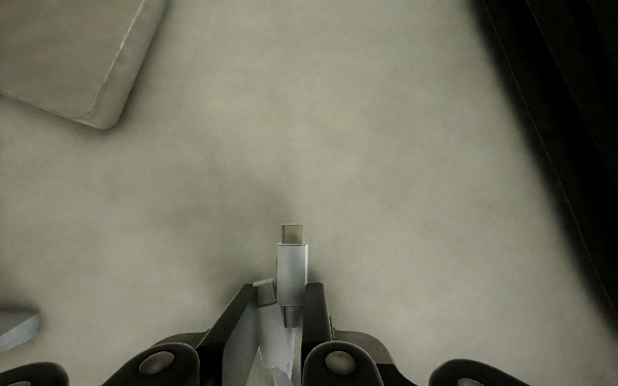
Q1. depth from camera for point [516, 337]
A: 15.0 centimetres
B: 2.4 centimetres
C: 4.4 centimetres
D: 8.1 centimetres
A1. D

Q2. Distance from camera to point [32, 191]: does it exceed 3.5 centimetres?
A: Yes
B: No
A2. A

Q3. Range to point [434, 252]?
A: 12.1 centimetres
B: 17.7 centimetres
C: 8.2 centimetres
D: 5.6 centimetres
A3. C

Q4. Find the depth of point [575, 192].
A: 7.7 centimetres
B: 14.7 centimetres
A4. A

